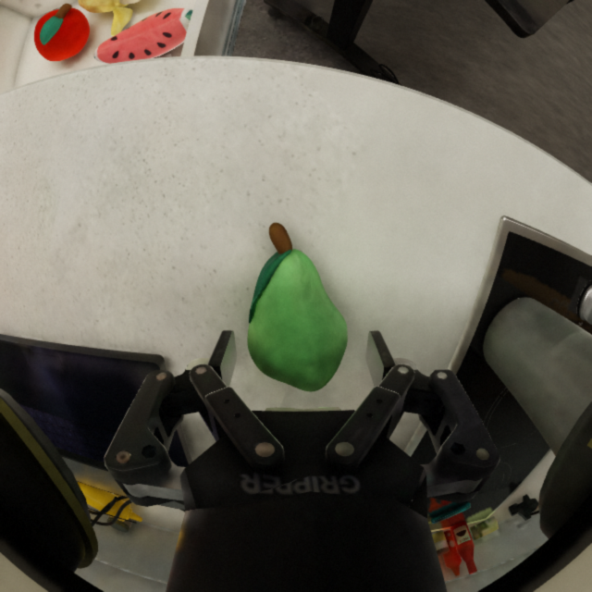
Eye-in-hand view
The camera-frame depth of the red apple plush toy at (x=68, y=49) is 210 mm.
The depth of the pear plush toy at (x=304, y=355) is 151 mm.
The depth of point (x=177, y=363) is 230 mm.
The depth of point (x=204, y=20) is 183 mm.
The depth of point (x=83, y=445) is 258 mm.
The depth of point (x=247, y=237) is 193 mm.
